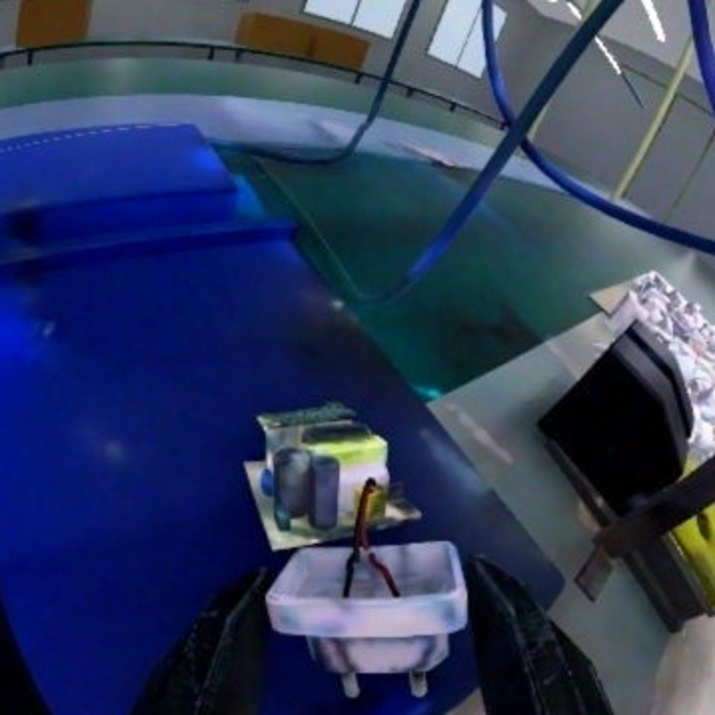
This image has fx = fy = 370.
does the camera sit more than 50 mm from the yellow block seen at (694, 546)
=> yes
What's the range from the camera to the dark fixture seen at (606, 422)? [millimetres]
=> Estimated at 146 mm.
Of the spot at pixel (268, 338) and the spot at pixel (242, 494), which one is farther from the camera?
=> The spot at pixel (268, 338) sits farther back.
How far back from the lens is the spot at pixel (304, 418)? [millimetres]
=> 120 mm, roughly.
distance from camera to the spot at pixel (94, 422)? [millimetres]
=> Looks like 114 mm.
